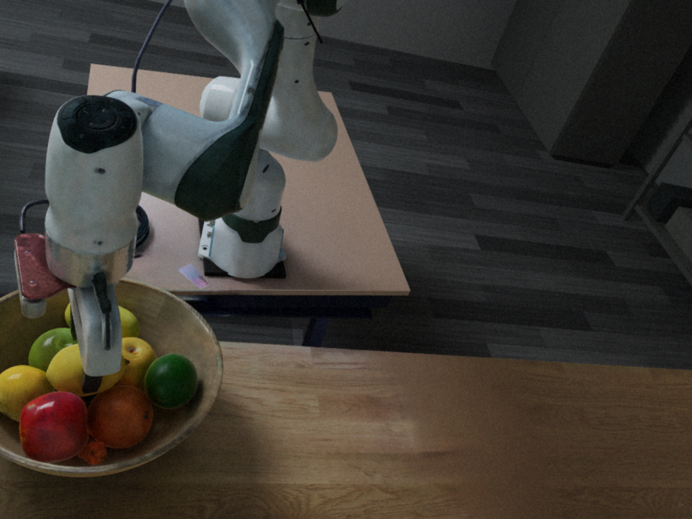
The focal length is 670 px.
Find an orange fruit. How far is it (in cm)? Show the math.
Pixel: (115, 413)
Edges: (119, 385), (119, 448)
Span in the image = 448 - 385 = 63 px
Physical span ≈ 7.6 cm
Depth = focal length × physical span / span in the image = 670 × 7.6 / 63 = 80.8 cm
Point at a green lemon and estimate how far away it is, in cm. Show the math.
Pixel: (176, 386)
Edges: (170, 353), (170, 408)
Span in the image = 408 - 353 = 55 px
Physical span ≈ 7.0 cm
Depth = focal length × physical span / span in the image = 670 × 7.0 / 55 = 85.3 cm
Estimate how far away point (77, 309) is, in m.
0.703
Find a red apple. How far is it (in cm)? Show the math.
Pixel: (45, 417)
Edges: (50, 392), (57, 461)
Span in the image = √((57 - 50)² + (461 - 392)²) = 69 px
Physical span ≈ 7.7 cm
Depth = focal length × physical span / span in the image = 670 × 7.7 / 69 = 74.8 cm
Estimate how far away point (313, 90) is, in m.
1.156
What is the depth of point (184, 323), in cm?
93.7
